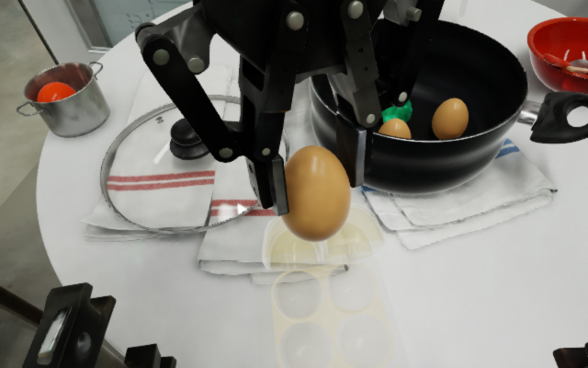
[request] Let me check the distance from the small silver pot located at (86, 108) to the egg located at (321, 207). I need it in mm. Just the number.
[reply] 480
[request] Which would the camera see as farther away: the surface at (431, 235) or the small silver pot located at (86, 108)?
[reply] small silver pot located at (86, 108)
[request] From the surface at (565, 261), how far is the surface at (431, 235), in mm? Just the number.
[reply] 133
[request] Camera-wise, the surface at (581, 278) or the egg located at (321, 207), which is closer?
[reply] egg located at (321, 207)
